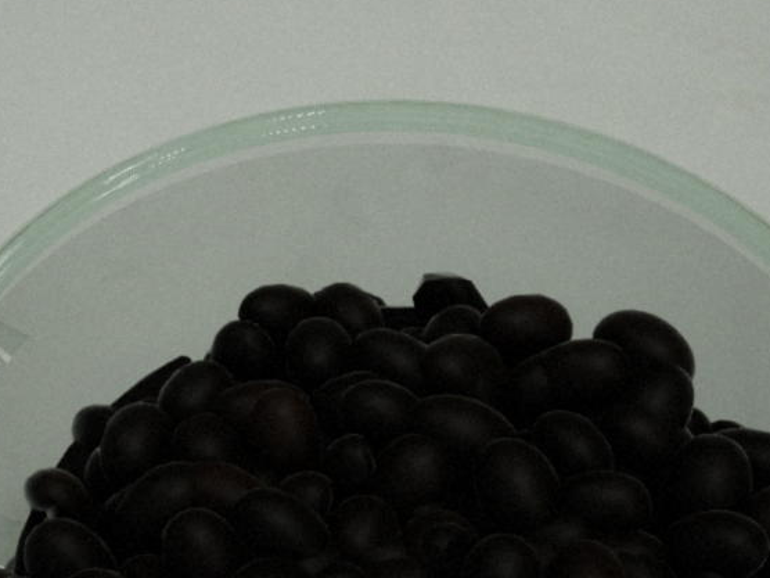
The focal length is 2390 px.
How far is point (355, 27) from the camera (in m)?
0.359
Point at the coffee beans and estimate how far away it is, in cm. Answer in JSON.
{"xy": [225, 573], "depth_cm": 21.4}
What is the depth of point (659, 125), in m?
0.343
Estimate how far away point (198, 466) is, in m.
0.224
